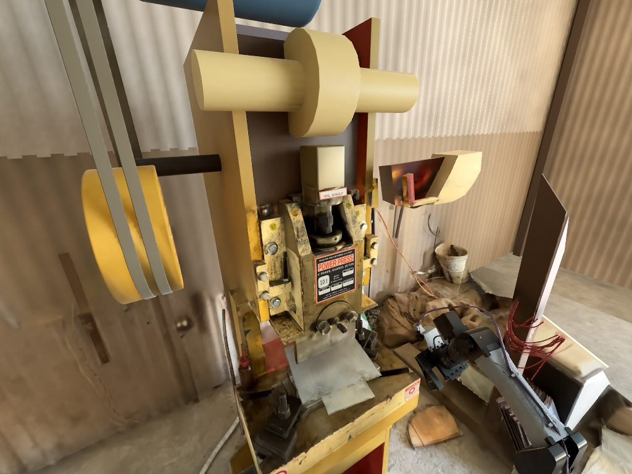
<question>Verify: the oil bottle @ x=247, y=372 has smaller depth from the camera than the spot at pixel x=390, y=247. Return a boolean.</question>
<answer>true</answer>
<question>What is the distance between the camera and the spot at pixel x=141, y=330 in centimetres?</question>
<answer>140.2 centimeters</answer>
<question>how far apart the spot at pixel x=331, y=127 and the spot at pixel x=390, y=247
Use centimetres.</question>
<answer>182.4 centimeters</answer>
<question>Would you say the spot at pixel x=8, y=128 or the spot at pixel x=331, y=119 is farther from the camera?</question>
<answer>the spot at pixel x=8, y=128</answer>
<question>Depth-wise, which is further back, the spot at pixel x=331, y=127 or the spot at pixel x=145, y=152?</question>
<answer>the spot at pixel x=145, y=152</answer>
